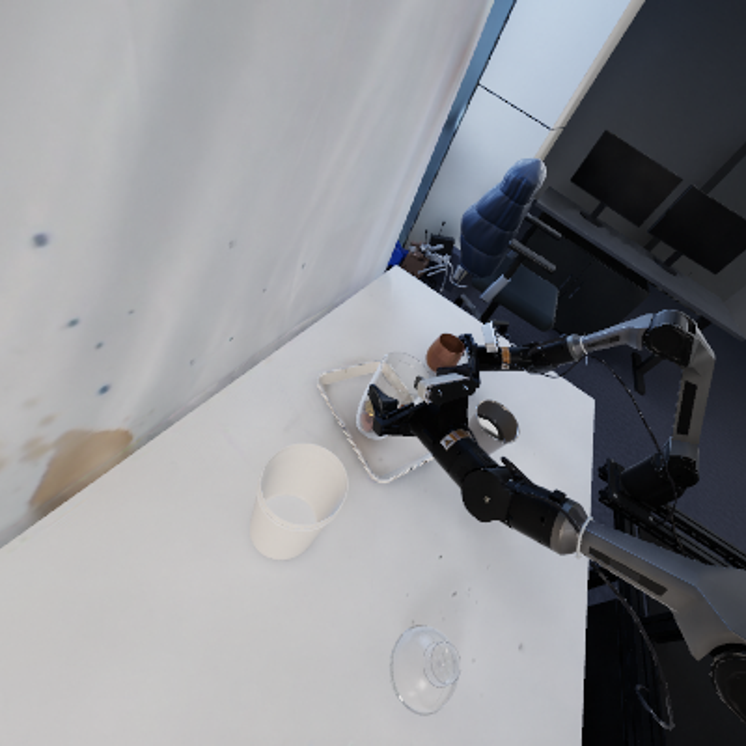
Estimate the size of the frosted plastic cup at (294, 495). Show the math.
Physical span ≈ 15.5 cm
Edge pixels: (252, 542), (333, 454)
Apparent span = sqrt((333 - 252)^2 + (542 - 454)^2) = 120 px
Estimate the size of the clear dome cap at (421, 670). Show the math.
Physical span ≈ 8.6 cm
Edge pixels: (397, 695), (451, 641)
Apparent span = sqrt((451 - 397)^2 + (695 - 641)^2) = 76 px
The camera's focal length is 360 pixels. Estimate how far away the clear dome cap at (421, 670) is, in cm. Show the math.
Distance from the camera = focal length * physical span / apparent span = 360 * 8.6 / 76 = 40.7 cm
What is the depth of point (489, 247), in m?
1.793
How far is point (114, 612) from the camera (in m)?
0.383
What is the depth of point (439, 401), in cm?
45.8
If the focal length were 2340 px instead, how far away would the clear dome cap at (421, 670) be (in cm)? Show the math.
Distance from the camera = focal length * physical span / apparent span = 2340 * 8.6 / 76 = 264.8 cm
